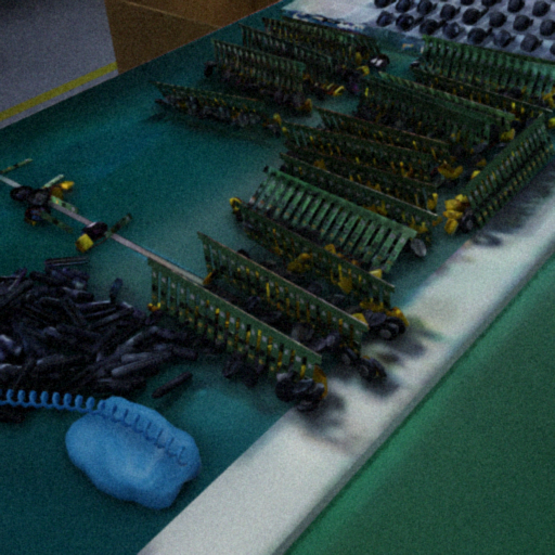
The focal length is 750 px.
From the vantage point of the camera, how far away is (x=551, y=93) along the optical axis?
1.988 ft

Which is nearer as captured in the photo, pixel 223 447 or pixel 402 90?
pixel 223 447

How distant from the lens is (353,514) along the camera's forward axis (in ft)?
1.120

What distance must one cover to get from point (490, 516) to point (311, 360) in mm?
109

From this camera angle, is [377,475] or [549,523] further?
[377,475]

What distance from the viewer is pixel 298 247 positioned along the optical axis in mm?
449

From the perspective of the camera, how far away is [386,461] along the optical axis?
0.363 meters

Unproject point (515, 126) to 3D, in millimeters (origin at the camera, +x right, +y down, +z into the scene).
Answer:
(185, -117, 582)

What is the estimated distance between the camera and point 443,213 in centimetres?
48.9

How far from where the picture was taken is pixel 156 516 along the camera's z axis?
0.337m

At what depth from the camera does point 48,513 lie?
0.341 metres

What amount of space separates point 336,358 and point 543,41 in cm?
44.6

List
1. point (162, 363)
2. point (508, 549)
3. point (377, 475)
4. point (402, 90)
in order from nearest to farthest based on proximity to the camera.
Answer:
point (508, 549)
point (377, 475)
point (162, 363)
point (402, 90)

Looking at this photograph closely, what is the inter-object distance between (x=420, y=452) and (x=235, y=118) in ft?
1.160

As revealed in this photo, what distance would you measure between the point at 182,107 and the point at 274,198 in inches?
7.64

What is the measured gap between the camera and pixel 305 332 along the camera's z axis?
0.402 meters

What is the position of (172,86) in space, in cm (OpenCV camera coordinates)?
(-8.7, -16.0, 62.6)
